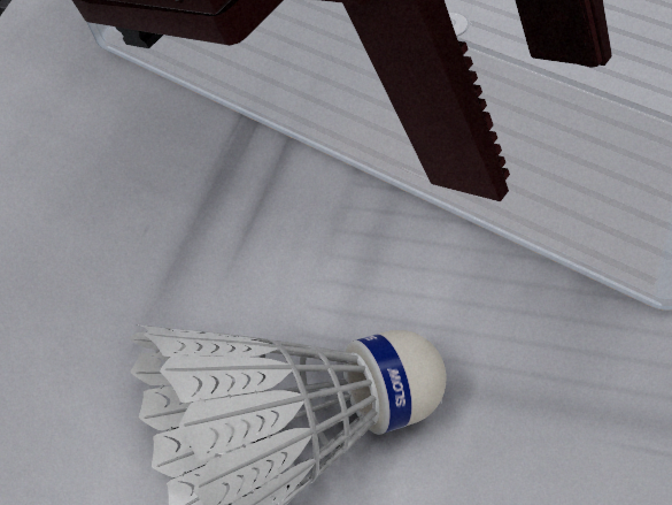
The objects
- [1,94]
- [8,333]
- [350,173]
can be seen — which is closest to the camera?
[8,333]

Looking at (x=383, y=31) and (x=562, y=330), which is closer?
(x=383, y=31)

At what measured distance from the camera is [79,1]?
0.168m

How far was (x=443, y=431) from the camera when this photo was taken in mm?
257

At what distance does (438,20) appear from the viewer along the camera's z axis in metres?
0.196

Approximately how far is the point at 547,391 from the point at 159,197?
147 mm

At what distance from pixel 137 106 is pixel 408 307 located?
139mm

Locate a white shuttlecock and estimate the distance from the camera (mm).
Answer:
(410, 384), 242 mm

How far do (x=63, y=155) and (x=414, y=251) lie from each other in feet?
0.450

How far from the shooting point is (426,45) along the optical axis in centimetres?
20.0

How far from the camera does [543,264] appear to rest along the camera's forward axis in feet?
0.936

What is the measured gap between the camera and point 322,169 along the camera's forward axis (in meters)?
0.322

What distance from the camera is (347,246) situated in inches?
11.82

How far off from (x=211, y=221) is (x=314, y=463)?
11.2 cm

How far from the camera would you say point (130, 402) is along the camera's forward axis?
27.7 cm

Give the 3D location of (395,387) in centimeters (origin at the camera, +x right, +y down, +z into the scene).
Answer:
(1.5, 3.4, 24.0)

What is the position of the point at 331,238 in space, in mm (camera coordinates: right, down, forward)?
(-1, -4, 303)

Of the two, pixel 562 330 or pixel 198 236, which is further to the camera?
pixel 198 236
